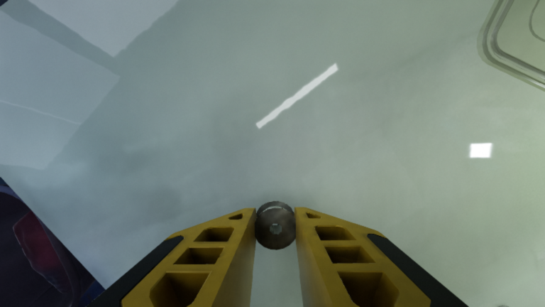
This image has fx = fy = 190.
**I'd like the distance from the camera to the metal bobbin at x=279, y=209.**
8.6cm

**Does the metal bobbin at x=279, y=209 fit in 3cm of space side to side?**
yes

